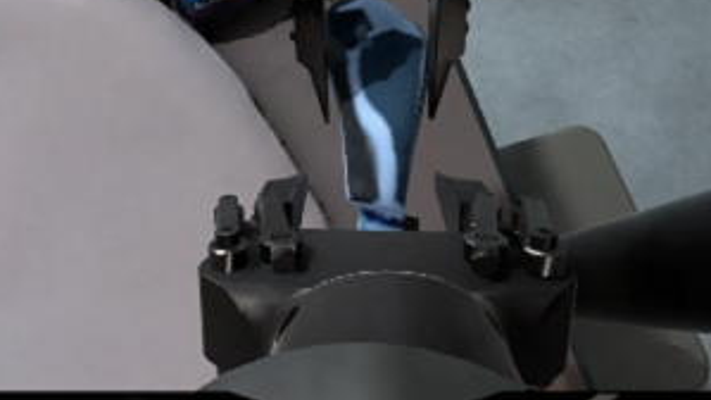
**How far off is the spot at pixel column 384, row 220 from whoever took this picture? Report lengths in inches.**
9.2 inches

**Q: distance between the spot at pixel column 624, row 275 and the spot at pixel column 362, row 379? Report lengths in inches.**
22.7 inches

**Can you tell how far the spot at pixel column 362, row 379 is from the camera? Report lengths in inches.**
2.0 inches

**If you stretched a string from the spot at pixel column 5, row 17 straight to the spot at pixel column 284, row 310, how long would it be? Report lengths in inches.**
15.9 inches

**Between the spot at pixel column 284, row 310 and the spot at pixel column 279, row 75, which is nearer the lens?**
The spot at pixel column 284, row 310

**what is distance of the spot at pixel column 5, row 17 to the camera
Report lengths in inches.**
14.7 inches

